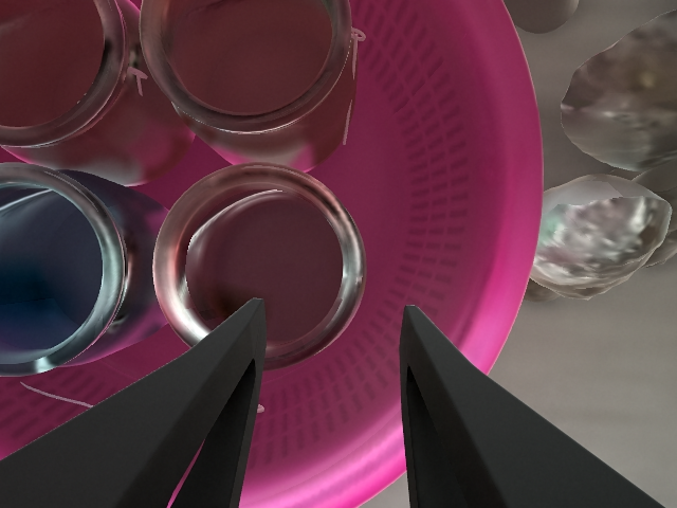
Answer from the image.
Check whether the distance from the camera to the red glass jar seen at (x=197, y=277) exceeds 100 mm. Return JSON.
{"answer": true}
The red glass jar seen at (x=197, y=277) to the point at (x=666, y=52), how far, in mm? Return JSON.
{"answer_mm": 201}
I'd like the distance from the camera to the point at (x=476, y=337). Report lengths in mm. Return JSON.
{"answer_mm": 181}
